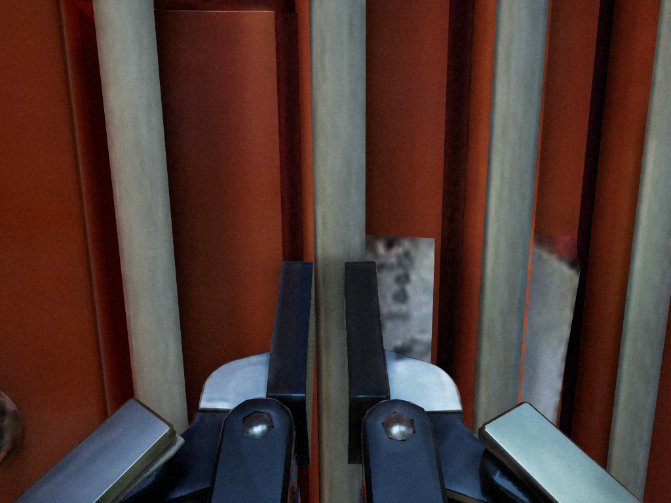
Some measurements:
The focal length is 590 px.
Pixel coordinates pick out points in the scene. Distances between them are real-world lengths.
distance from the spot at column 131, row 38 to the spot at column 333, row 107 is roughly 4.3 cm
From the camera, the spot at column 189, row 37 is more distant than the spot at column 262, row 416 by 3.9 cm.
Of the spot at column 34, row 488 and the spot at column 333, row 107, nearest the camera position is the spot at column 34, row 488.
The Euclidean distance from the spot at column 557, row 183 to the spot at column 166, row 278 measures 11.3 cm.
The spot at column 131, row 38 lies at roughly 11.5 cm from the camera.
